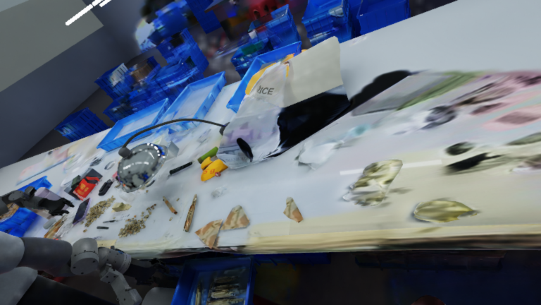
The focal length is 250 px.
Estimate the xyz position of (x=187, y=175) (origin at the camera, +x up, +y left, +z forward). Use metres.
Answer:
(-0.108, 0.392, 1.205)

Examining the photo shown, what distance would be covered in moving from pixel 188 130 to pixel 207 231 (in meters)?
0.817

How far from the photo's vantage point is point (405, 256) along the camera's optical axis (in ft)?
3.617

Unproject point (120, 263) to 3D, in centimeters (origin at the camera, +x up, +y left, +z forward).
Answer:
(-31.2, 42.4, 71.6)

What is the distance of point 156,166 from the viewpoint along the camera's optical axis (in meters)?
1.044

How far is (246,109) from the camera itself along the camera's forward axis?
1.092 m

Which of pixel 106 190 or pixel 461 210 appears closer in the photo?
pixel 461 210

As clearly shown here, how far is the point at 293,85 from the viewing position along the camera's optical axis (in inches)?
40.01

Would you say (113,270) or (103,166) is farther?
(103,166)

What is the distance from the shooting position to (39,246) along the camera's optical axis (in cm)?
54.1

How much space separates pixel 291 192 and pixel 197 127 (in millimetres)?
890

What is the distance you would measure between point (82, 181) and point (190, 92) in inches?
36.29

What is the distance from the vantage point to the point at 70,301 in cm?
92.6

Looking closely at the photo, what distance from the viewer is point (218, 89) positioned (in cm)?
172.2

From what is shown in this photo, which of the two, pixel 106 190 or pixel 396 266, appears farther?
pixel 106 190

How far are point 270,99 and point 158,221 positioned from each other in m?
0.688

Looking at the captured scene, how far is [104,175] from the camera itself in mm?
1648
